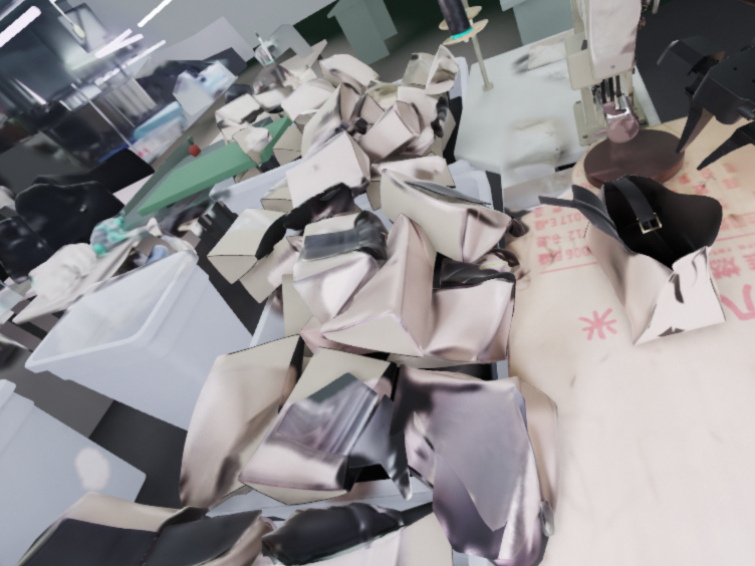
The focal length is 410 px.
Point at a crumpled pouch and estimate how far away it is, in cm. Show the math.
Location: (353, 426)
Edge pixels: (318, 347), (324, 499)
Span in the image = sqrt((324 - 318)**2 + (499 - 347)**2) = 152 px
Real span ~ 25.3 cm
Distance from the camera = focal length * real span / span in the image = 410 * 25.3 / 152 = 68.2 cm
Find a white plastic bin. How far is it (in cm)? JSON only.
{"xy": [169, 338], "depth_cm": 161.9}
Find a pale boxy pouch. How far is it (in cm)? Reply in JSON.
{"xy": [310, 180], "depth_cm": 105.1}
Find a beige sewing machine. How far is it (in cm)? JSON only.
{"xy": [597, 67], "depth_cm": 70.5}
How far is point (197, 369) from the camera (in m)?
1.739
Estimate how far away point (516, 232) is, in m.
0.870
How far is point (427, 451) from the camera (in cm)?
55.9
